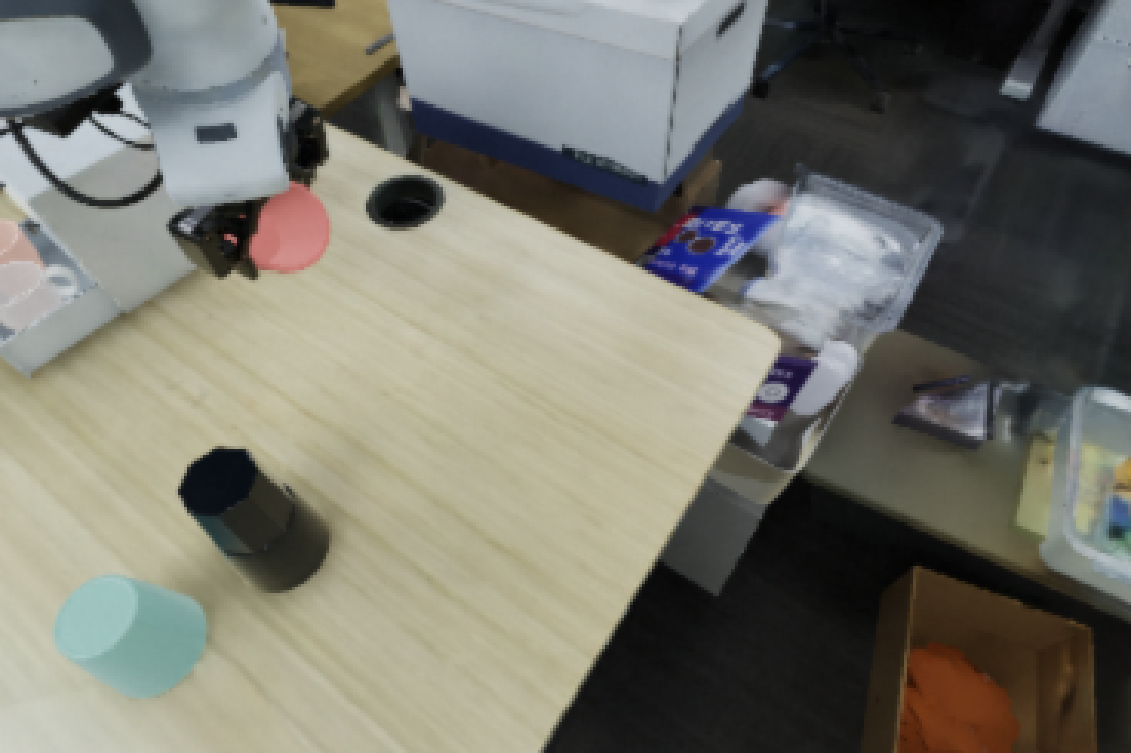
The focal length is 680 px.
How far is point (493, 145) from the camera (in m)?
1.124
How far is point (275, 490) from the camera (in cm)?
49.0
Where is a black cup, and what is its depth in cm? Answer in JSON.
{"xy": [244, 499], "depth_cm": 45.6}
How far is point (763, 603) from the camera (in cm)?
138.0
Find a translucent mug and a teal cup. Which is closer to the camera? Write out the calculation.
Translucent mug: pixel (26, 281), depth ≈ 69.5 cm
Teal cup: pixel (142, 631), depth ≈ 46.5 cm
Comparison: 46.5 < 69.5
Answer: teal cup
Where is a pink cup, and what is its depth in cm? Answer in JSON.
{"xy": [4, 235], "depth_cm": 72.8}
